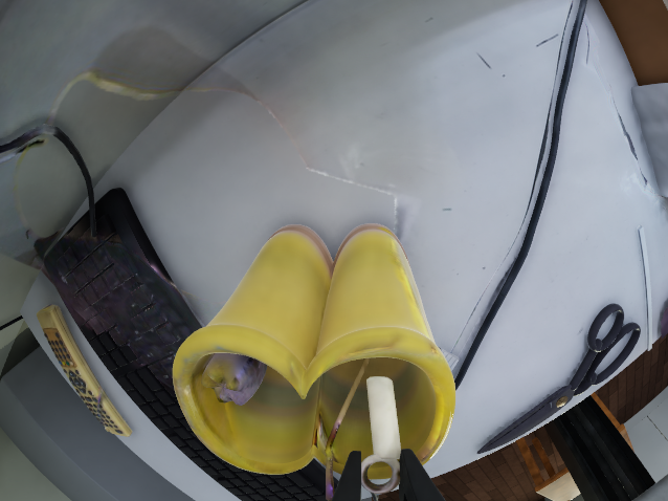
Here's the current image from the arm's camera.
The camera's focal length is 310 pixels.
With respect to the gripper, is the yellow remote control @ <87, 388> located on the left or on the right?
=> I'm going with left.
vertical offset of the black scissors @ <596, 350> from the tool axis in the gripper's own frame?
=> The up/down offset of the black scissors @ <596, 350> from the tool axis, in the gripper's own frame, is 2.8 inches down.
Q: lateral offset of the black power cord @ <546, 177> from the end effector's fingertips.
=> 4.9 inches right to line up with the black power cord @ <546, 177>.
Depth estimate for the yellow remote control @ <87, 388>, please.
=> Close to 9.4 inches.
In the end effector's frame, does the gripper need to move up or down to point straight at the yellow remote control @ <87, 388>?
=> For pointing at the yellow remote control @ <87, 388>, the required vertical shift in the tool frame is down.
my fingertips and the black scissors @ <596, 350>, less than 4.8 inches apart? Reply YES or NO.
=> NO
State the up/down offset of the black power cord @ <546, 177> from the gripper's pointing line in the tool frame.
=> Move 3.2 inches up.
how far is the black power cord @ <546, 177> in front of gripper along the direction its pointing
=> Still 5.2 inches.
